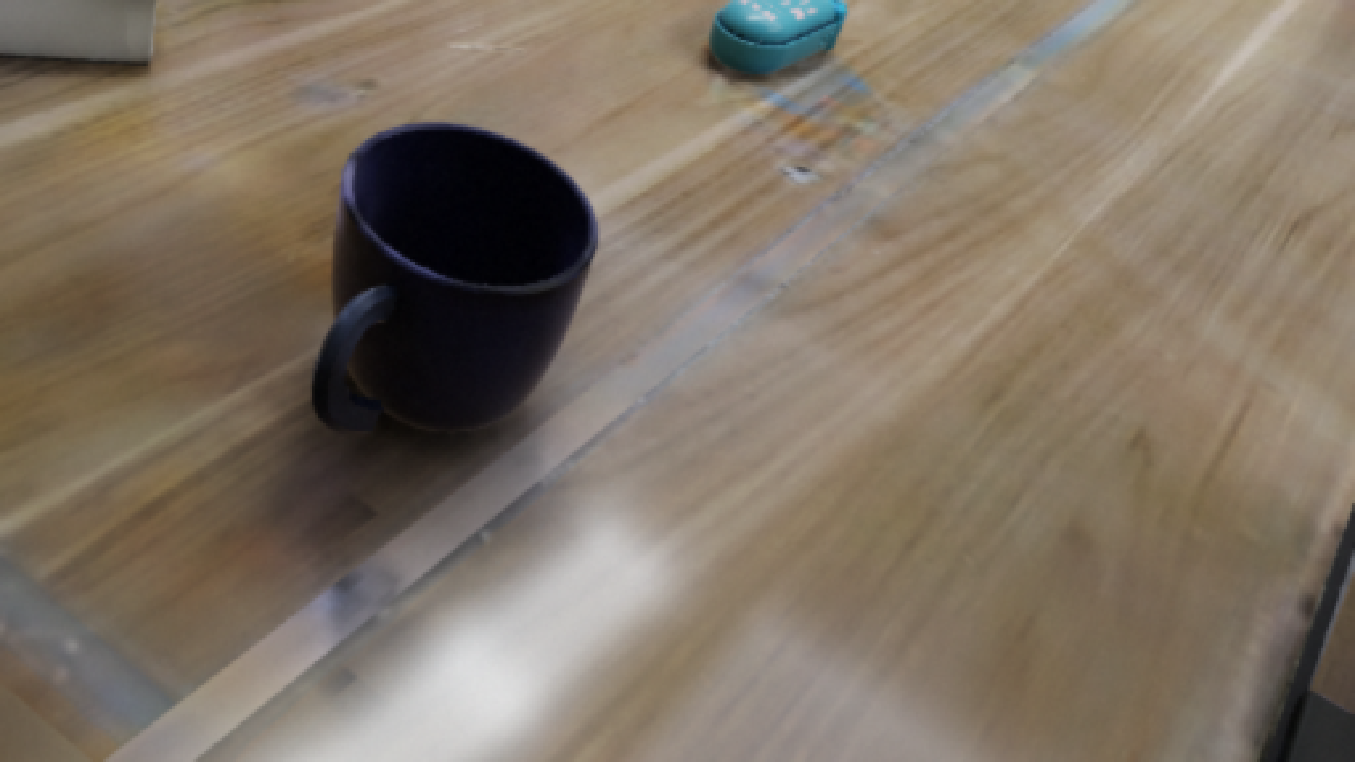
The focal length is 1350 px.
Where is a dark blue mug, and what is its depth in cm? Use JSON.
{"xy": [432, 342], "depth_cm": 42.7}
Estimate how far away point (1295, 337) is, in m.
0.683
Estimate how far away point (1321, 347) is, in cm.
68.2
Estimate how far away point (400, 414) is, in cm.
46.4
